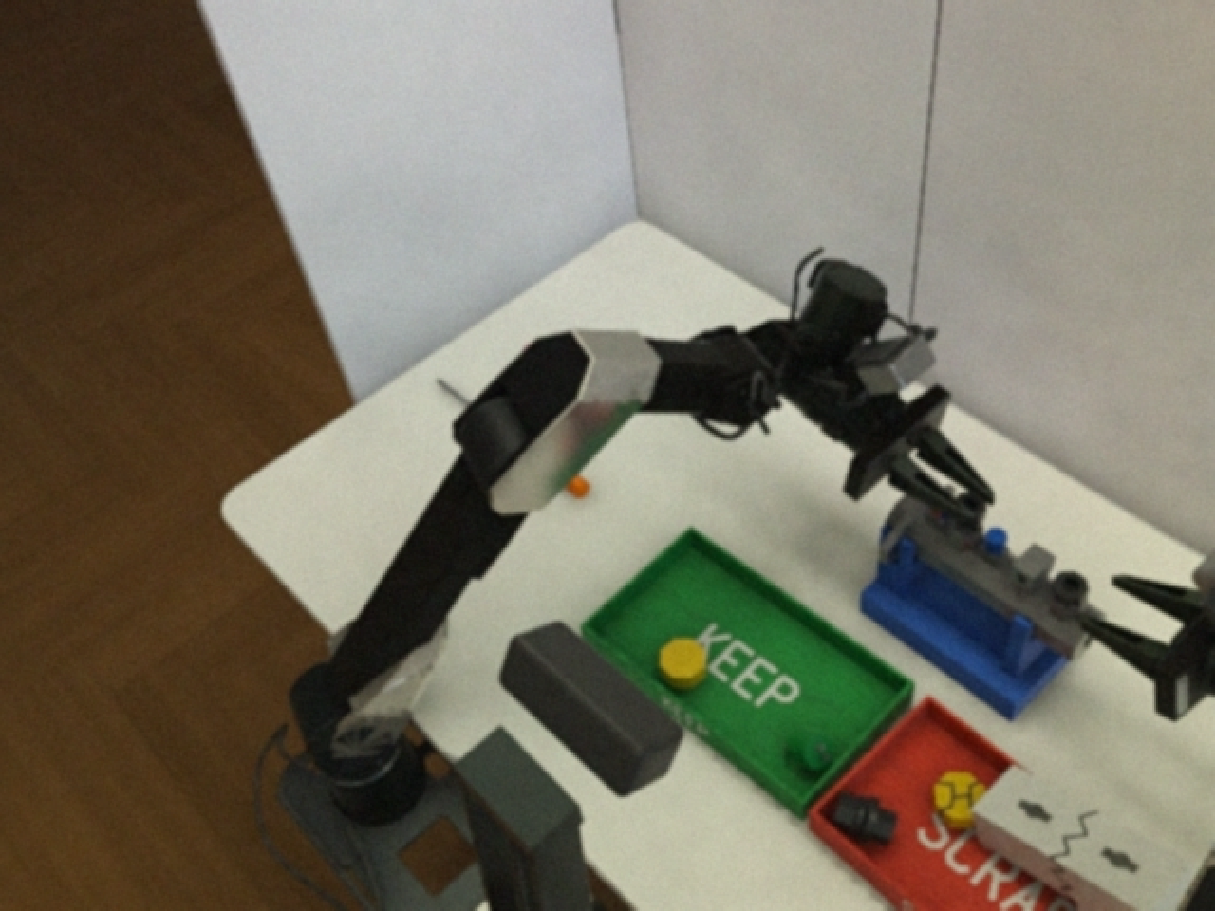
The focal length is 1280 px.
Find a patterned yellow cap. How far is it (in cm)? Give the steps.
Position in the image: (952, 803)
Opposite edges: (958, 772), (958, 827)
Size in the image = 827 − 772 = 55 px
Actual size ≈ 4.1 cm
Distance = focal length × actual size ÷ size in the image = 1280 × 4.1 ÷ 55 = 95.4 cm
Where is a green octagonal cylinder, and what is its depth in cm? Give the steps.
Position in the image: (815, 750)
Opposite edges: (788, 741), (833, 756)
Size in the image = √((833 − 788)² + (756 − 741)²) = 47 px
Actual size ≈ 3.7 cm
Distance = focal length × actual size ÷ size in the image = 1280 × 3.7 ÷ 47 = 100.8 cm
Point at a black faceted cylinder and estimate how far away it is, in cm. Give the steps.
Position in the image: (853, 813)
Opposite edges: (831, 808), (893, 829)
Size in the image = √((893 − 831)² + (829 − 808)²) = 65 px
Actual size ≈ 4.9 cm
Distance = focal length × actual size ÷ size in the image = 1280 × 4.9 ÷ 65 = 96.5 cm
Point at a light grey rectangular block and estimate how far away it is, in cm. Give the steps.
Position in the image: (1022, 813)
Opposite edges: (1056, 889), (1099, 812)
Size in the image = √((1099 − 1056)² + (889 − 812)²) = 88 px
Actual size ≈ 6.4 cm
Distance = focal length × actual size ÷ size in the image = 1280 × 6.4 ÷ 88 = 93.1 cm
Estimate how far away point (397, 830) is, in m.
1.164
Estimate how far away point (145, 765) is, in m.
1.976
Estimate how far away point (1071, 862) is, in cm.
90.2
